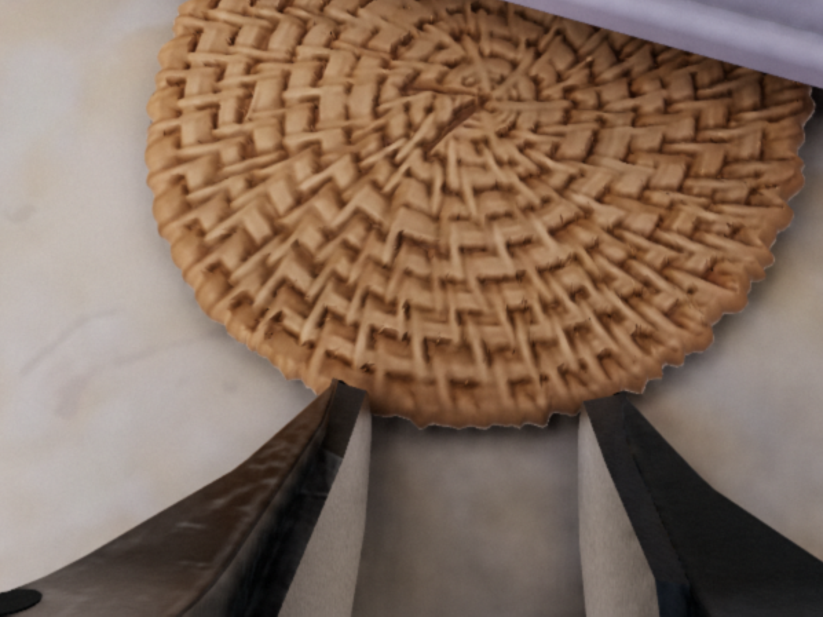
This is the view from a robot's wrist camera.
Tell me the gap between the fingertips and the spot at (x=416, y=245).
0.024m
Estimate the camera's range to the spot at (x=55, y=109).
0.177m
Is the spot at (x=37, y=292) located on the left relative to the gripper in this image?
Yep
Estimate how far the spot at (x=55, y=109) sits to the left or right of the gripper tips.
0.064m to the left
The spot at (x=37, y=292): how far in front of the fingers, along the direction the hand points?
0.020m
